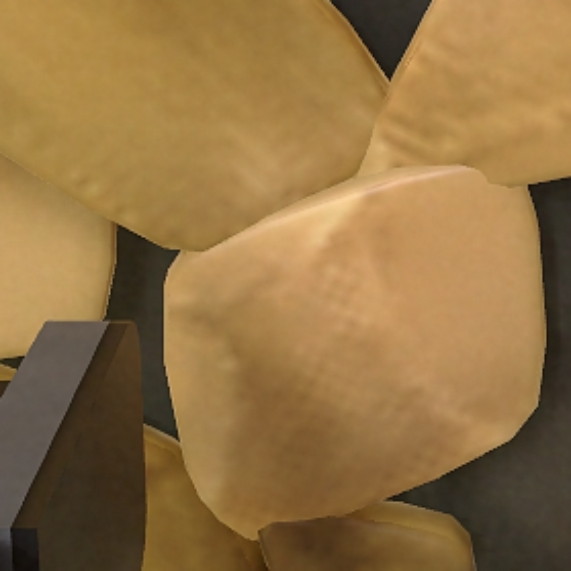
**Ignore everything else; how wide is the potato slice @ (x=316, y=330) in m? Tell me briefly.**
0.038 metres or so.

